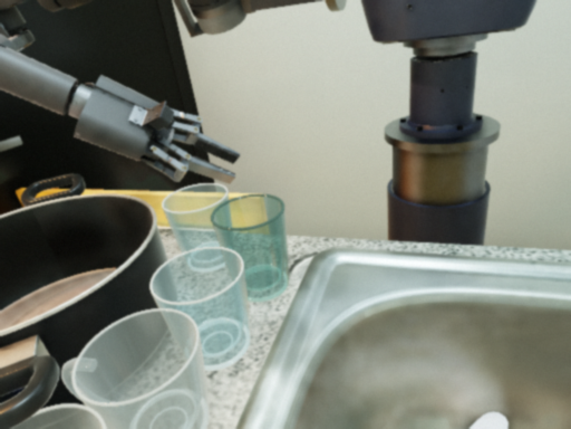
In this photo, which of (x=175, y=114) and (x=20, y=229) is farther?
(x=175, y=114)

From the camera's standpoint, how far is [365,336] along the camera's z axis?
0.376m

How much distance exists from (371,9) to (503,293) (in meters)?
0.424

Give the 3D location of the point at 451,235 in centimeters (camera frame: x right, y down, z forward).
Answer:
(28.6, 3.6, 68.9)

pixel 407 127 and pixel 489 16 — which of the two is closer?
pixel 489 16

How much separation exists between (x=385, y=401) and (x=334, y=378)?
94 mm

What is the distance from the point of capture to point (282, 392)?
0.986ft

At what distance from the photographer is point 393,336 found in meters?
0.389

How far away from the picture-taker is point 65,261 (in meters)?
0.482

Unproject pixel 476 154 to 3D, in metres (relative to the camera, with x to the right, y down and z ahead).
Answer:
(0.307, -0.096, 0.641)

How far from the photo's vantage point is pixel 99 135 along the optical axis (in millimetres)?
484

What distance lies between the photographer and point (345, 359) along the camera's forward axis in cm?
36.4

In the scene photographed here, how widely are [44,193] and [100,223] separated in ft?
1.852

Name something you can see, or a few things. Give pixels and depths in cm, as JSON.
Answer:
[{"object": "drinking glass", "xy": [219, 315], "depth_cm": 30.4}]

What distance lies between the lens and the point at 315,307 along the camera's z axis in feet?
1.241

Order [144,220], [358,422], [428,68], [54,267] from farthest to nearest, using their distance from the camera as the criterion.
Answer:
[428,68]
[54,267]
[144,220]
[358,422]

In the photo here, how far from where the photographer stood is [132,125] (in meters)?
0.501

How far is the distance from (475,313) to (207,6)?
62.7cm
